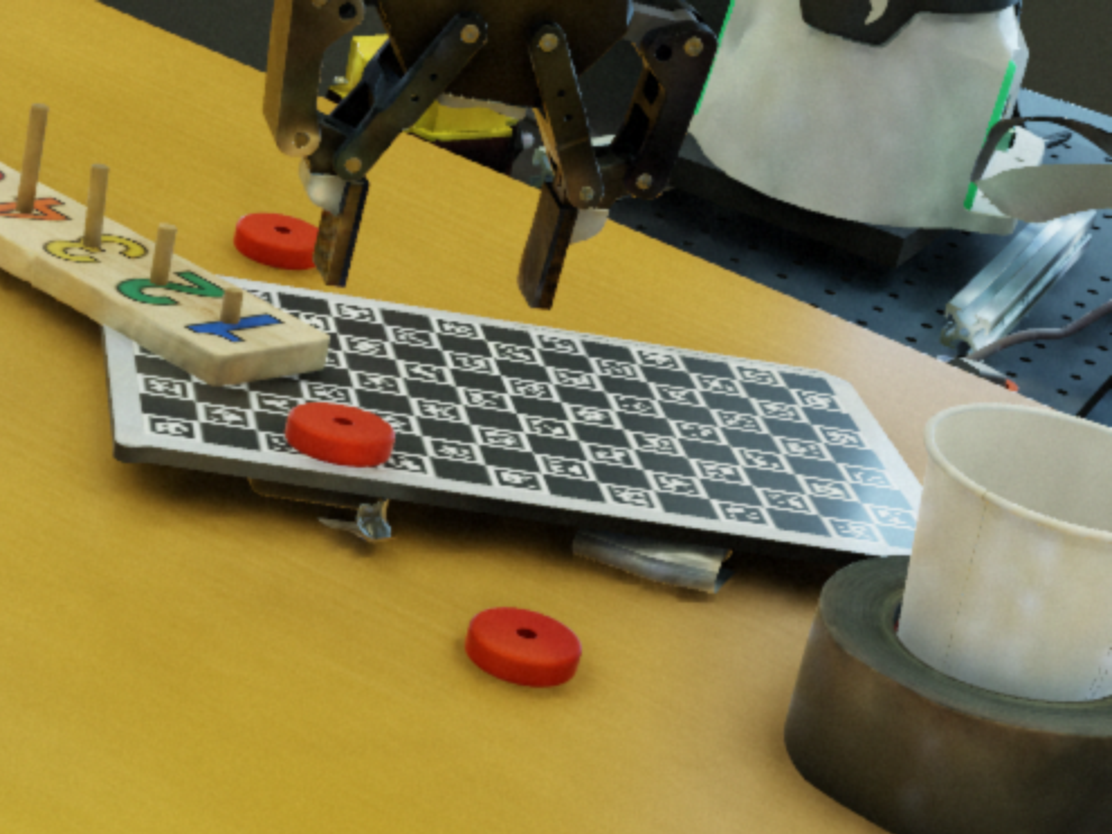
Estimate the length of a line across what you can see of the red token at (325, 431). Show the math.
Real span ≈ 3.7 cm
Opposite edges: (285, 424), (392, 445)
Span in pixels = sqrt((392 - 285)^2 + (445 - 424)^2) = 109 px
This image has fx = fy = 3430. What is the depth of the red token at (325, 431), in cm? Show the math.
Distance = focal length * real span / span in pixels = 3430 * 3.7 / 109 = 116.4 cm
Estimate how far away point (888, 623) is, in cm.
106.9
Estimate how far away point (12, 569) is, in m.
1.087
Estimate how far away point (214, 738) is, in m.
1.018
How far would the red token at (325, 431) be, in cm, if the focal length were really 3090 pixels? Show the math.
Distance = focal length * real span / span in pixels = 3090 * 3.7 / 109 = 104.9 cm
